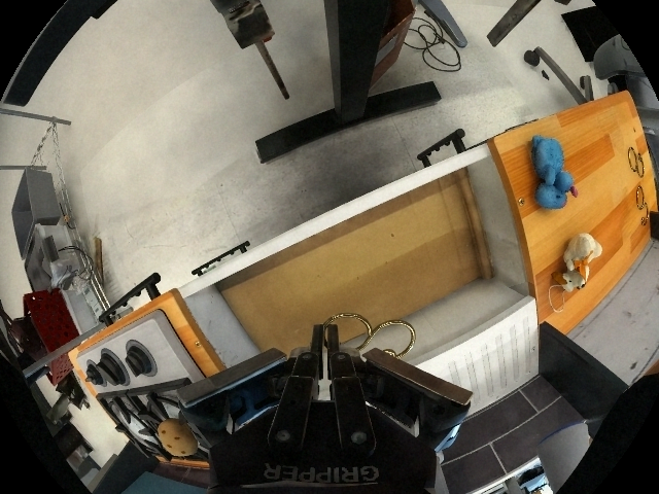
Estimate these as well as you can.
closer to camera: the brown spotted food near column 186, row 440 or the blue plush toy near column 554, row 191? blue plush toy
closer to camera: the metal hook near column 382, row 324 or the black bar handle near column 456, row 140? metal hook
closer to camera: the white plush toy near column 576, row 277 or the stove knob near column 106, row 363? white plush toy
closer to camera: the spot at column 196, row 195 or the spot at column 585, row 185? spot at column 585, row 185
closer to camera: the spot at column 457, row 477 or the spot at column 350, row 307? spot at column 457, row 477
